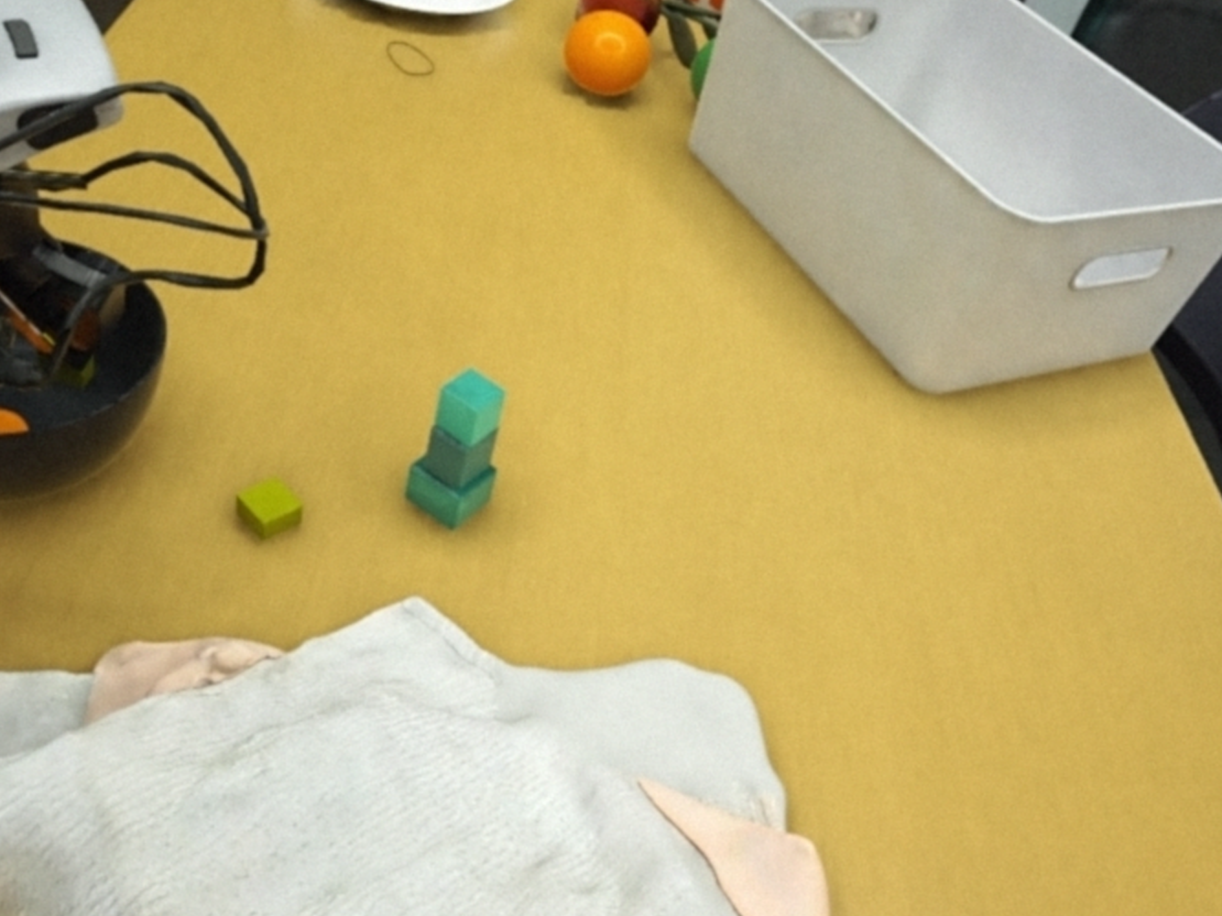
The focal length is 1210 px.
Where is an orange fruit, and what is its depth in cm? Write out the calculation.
Pixel: (594, 46)
Opposite edges: (562, 53), (650, 53)
Span in the image = 650 - 562 = 88 px
Physical span ≈ 8.0 cm
Distance = focal length * physical span / span in the image = 1210 * 8.0 / 88 = 110.0 cm
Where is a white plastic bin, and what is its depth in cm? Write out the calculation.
Pixel: (1072, 182)
Opposite edges: (720, 20), (1161, 332)
Span in the image = sqrt((1161 - 720)^2 + (332 - 20)^2) = 540 px
Physical span ≈ 43.8 cm
Distance = focal length * physical span / span in the image = 1210 * 43.8 / 540 = 98.1 cm
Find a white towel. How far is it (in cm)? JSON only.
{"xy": [484, 913], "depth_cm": 49.6}
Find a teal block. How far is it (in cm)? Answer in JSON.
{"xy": [475, 398], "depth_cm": 64.7}
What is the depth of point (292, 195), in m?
0.90
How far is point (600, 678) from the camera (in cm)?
62.0
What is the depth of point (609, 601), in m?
0.68
